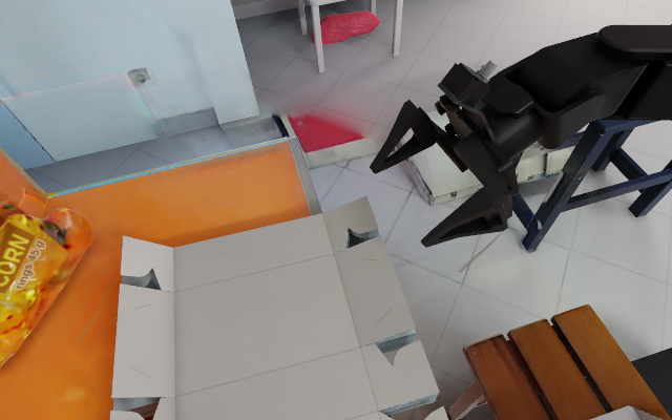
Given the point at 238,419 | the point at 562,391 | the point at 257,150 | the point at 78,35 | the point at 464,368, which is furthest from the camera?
the point at 78,35

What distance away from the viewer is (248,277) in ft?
1.419

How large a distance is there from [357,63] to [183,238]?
6.089 feet

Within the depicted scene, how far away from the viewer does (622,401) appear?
0.764 meters

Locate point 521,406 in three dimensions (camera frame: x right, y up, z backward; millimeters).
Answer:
(347, -368, -768)

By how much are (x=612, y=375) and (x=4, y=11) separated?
196.1cm

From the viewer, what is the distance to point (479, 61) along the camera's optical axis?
2.114 m

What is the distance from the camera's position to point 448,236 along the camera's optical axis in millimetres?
381

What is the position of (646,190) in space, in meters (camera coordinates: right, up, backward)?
(1.091, 0.068, -1.442)

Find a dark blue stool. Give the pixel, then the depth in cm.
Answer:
(608, 148), 155.3 cm

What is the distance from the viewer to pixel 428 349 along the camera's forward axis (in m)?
1.278

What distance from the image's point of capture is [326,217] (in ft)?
1.548

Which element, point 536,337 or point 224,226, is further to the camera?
point 536,337

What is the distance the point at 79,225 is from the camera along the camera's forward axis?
471 mm

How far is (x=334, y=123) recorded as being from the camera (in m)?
1.898

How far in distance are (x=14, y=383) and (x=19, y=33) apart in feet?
4.795

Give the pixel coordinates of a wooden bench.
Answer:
[575,359]

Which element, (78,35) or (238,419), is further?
(78,35)

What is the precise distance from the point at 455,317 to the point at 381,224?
1.409ft
